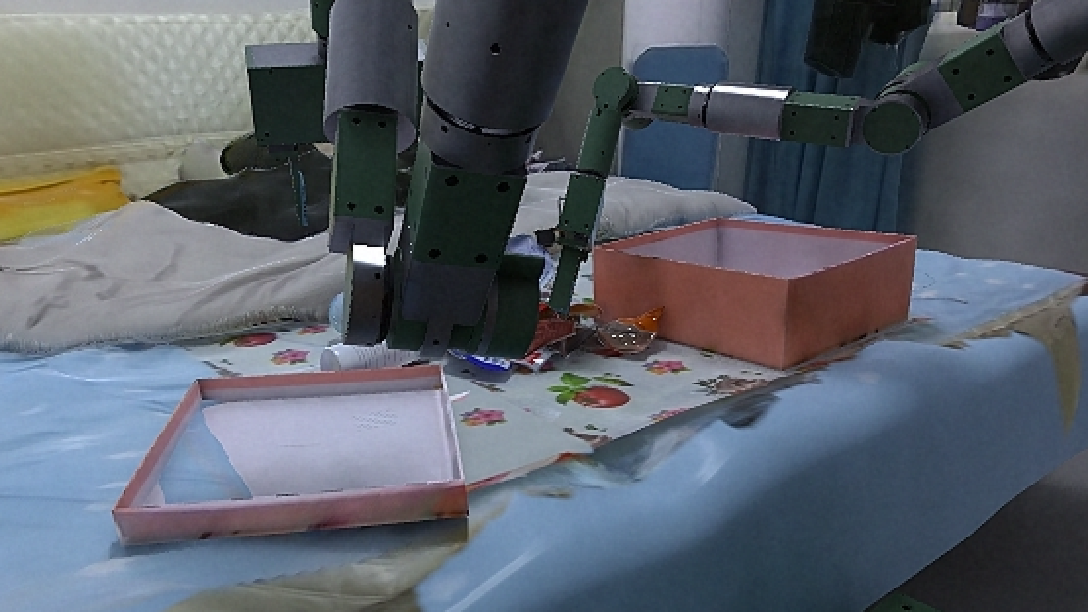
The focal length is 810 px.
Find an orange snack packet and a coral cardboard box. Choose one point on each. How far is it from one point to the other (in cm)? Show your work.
Orange snack packet: pixel (616, 338), depth ~ 107.0 cm
Coral cardboard box: pixel (751, 314), depth ~ 99.1 cm
Difference in the image plane ~ 14.9 cm
Depth difference = 107.0 - 99.1 = 7.9 cm
Total distance = sqrt(difference in the image plane**2 + depth difference**2) = sqrt(14.9**2 + 7.9**2) = 16.9 cm
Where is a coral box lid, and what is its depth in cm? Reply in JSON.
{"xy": [340, 418], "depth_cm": 92.4}
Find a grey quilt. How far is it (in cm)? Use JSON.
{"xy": [165, 267], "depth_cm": 139.1}
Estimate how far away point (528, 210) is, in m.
1.607
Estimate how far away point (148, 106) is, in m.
2.235
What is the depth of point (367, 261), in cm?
46.9
